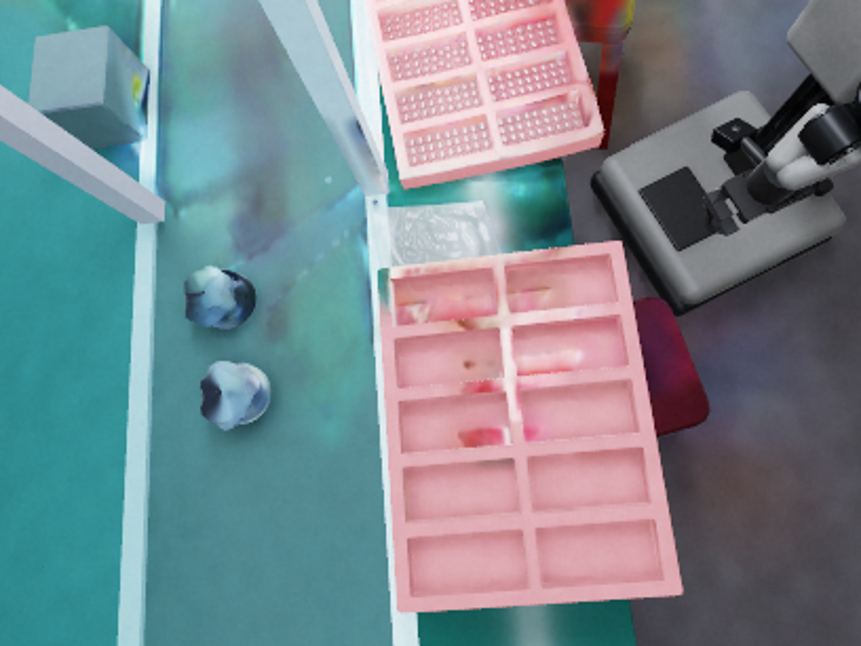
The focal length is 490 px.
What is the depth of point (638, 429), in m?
0.573
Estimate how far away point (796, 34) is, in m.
0.832
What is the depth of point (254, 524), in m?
0.699
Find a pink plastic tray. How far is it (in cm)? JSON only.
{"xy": [528, 79], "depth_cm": 78.2}
